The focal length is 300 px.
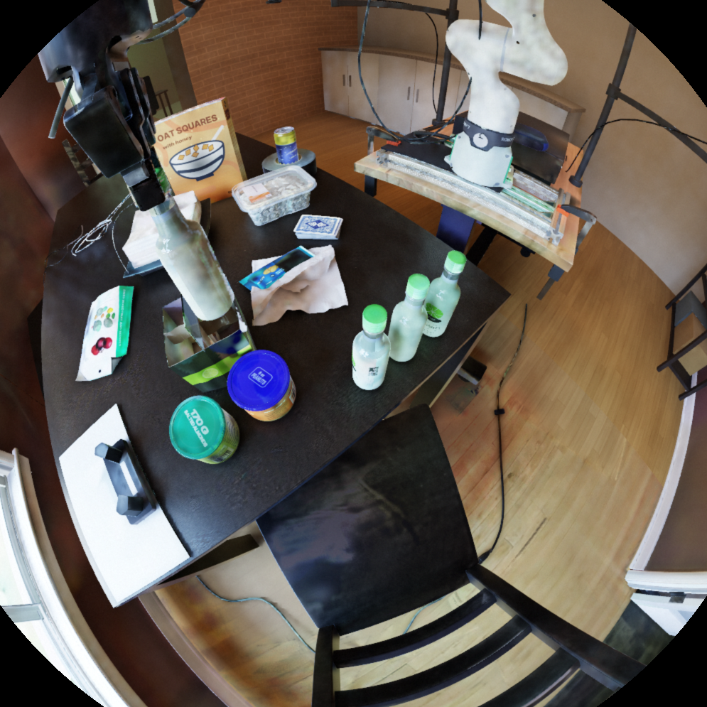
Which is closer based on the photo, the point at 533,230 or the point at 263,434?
the point at 263,434

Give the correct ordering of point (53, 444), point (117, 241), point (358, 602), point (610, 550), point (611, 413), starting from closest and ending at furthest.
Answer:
point (53, 444), point (358, 602), point (117, 241), point (610, 550), point (611, 413)

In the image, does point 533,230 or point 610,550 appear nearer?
point 533,230

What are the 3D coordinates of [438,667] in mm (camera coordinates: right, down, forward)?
(138, 504, 271)

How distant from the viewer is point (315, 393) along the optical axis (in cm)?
43.7

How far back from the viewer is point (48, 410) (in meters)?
0.40

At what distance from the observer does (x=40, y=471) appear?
2.094 ft

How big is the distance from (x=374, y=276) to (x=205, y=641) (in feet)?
4.85

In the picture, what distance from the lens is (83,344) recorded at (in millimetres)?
468

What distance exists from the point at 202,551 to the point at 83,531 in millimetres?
260

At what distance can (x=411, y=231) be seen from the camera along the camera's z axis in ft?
2.00

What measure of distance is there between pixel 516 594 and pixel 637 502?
4.366 ft

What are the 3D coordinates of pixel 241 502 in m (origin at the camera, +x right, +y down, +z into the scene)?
(-0.155, 0.207, 0.360)

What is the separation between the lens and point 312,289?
0.53m

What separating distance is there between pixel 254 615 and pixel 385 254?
4.268ft

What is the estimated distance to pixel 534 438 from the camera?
1.10 meters

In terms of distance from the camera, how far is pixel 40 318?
0.91 m
